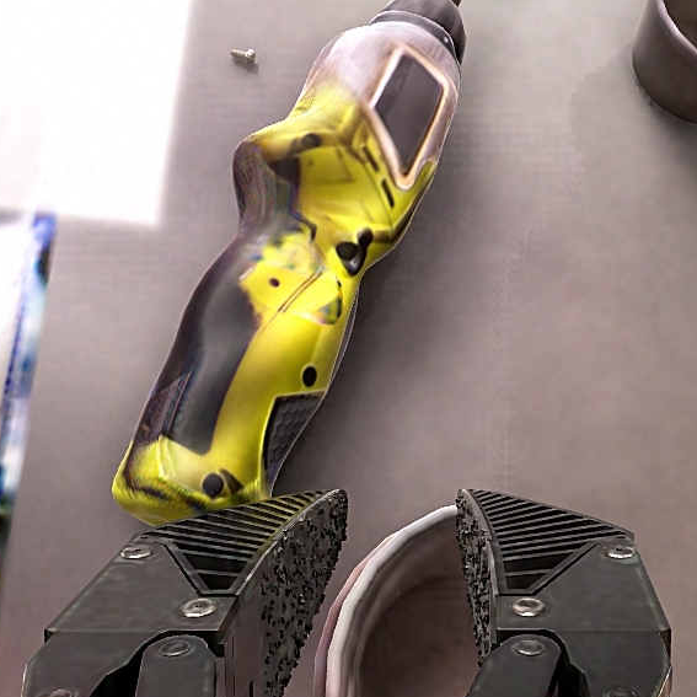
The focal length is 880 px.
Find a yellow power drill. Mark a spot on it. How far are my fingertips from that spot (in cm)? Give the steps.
Where the fingertips would meet: at (403, 519), depth ≈ 19.7 cm
Yellow power drill: at (299, 212), depth ≈ 27.2 cm
Forward = object depth - fingertip depth = 27.2 - 19.7 = 7.5 cm
Right of the fingertips ≈ -3.8 cm
Down from the fingertips ≈ -7.7 cm
Distance = √(forward² + right² + down²) = √(7.5² + (-3.8)² + (-7.7)²) = 11.4 cm
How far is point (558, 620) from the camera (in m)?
0.12
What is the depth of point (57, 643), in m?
0.12
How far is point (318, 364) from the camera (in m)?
0.27
